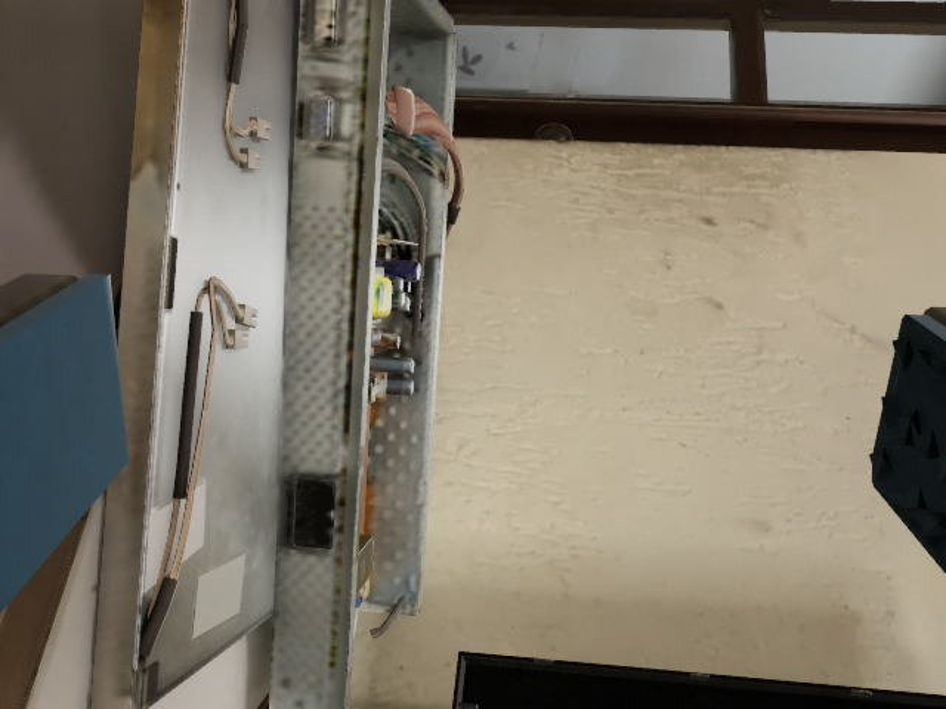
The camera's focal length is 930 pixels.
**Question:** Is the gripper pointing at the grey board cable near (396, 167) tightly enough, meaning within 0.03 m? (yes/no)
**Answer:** no

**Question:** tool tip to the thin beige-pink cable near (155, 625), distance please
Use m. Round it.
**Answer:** about 0.21 m

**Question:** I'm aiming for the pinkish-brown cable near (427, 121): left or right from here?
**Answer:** left

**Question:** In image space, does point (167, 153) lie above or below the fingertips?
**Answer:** above

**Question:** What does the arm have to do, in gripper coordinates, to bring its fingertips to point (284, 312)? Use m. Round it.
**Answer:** left 0.08 m, down 0.07 m, forward 0.27 m

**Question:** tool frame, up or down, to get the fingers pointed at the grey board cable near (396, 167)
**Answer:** down

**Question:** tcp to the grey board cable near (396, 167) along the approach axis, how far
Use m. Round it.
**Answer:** about 0.36 m

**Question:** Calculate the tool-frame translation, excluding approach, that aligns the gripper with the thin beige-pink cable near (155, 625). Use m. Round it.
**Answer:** left 0.10 m, down 0.13 m

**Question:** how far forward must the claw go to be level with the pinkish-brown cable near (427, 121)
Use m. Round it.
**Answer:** about 0.36 m

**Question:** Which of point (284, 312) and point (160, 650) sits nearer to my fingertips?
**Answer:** point (160, 650)

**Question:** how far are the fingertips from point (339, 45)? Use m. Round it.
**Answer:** about 0.29 m

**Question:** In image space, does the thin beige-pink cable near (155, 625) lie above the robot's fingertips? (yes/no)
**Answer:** no

